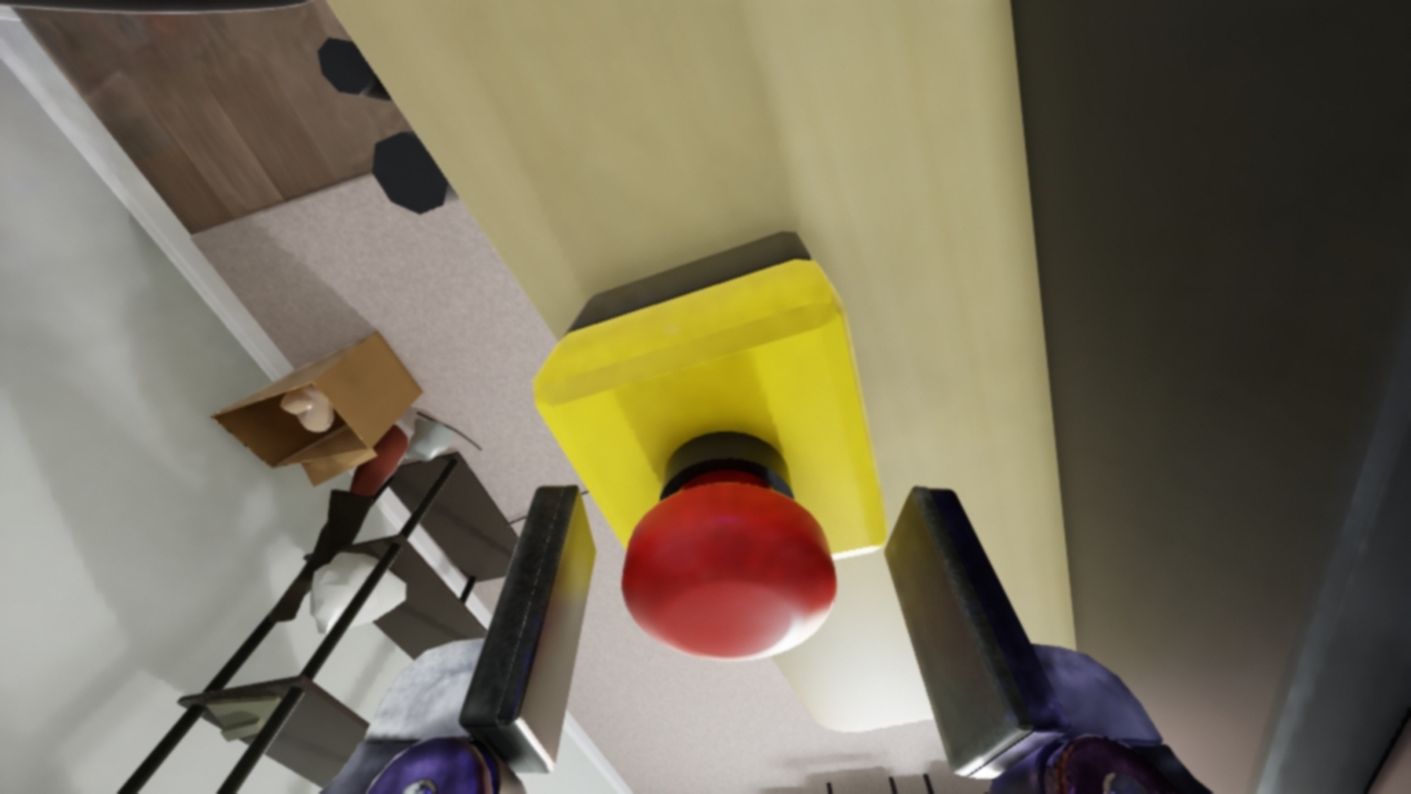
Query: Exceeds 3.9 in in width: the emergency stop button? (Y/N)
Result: N
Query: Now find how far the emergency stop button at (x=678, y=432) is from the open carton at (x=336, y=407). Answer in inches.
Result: 53.8
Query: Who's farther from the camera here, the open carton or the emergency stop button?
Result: open carton
